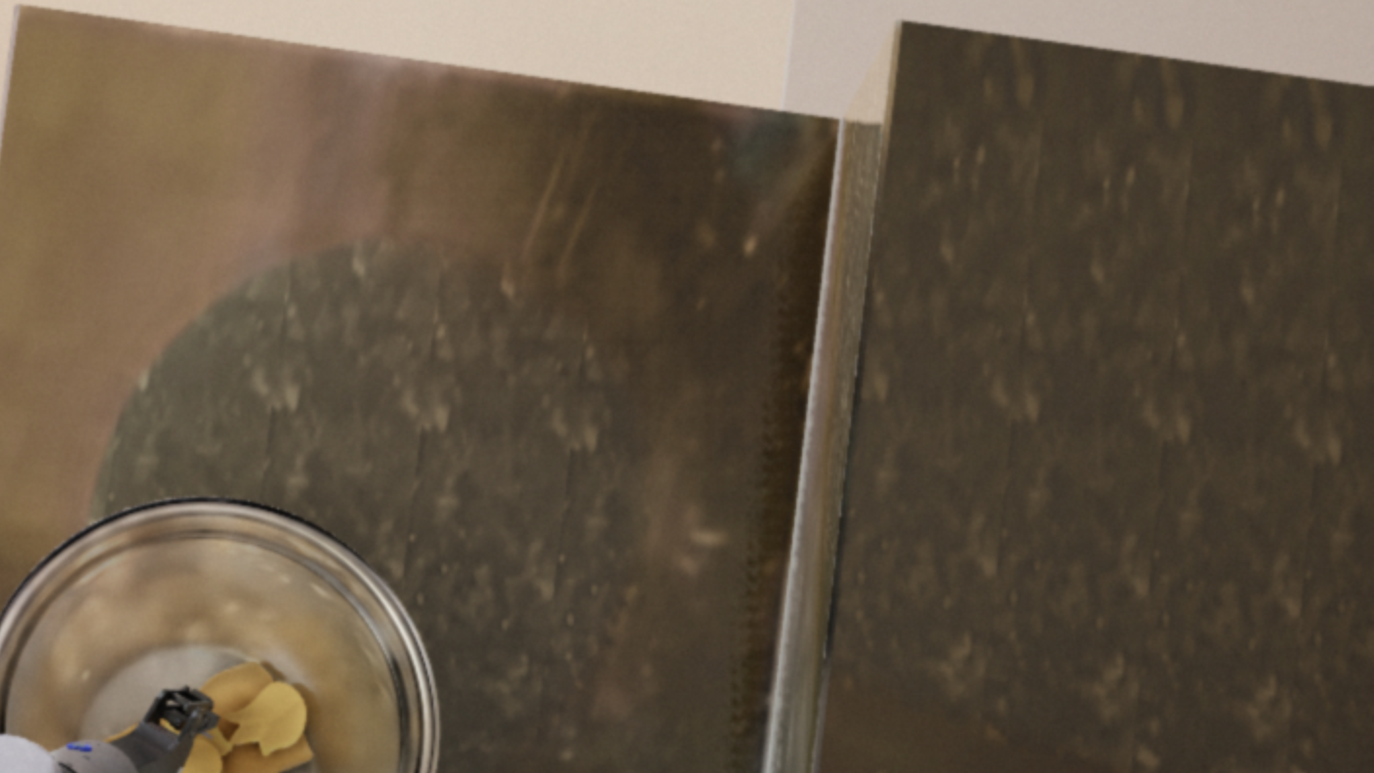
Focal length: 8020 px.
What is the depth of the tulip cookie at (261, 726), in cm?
452.4
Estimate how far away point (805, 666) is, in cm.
445.0
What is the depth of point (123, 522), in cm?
443.4
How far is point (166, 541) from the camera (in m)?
4.460
